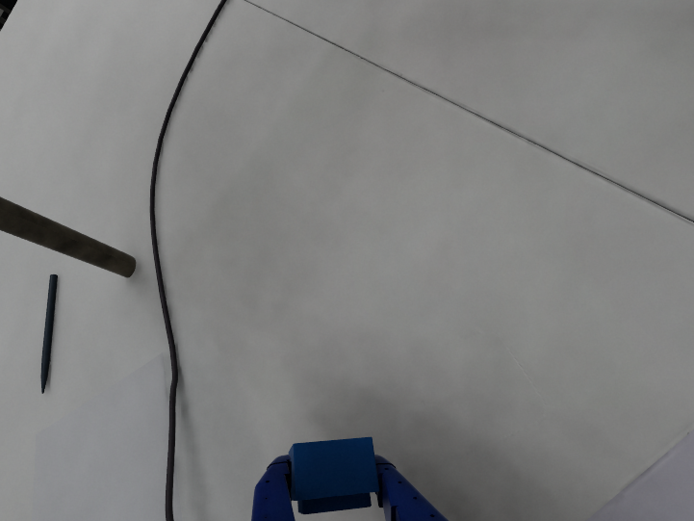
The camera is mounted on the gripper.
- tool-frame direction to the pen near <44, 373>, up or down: down
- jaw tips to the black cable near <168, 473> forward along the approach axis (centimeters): 8.2
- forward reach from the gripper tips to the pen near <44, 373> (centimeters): 24.6
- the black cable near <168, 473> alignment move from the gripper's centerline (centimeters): 10.8 to the left, 6.1 down
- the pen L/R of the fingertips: left
